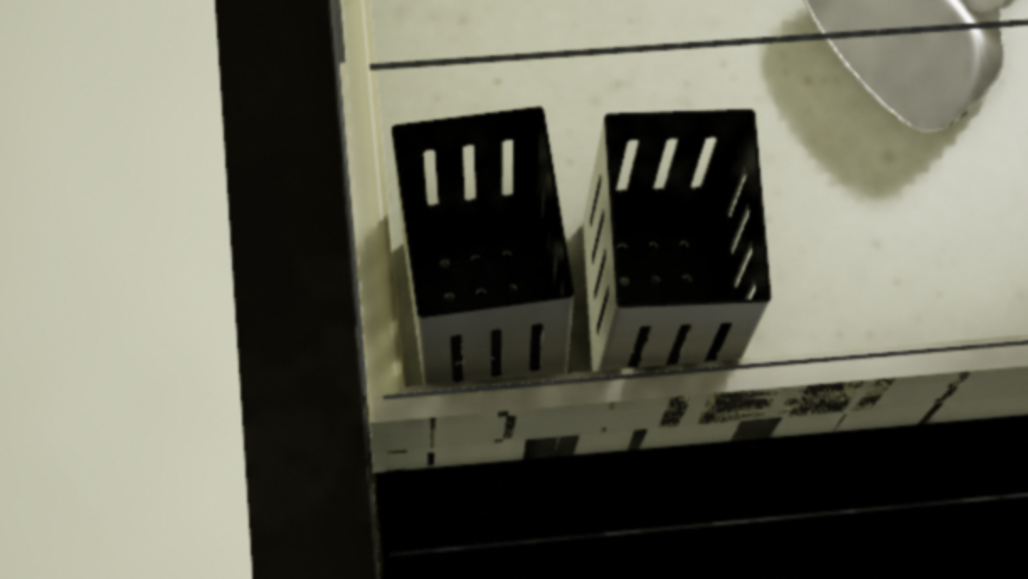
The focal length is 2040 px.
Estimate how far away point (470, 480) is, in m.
0.967
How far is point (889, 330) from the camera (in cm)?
92.4
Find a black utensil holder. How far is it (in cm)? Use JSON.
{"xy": [520, 223], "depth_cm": 91.6}
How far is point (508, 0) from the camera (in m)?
0.958
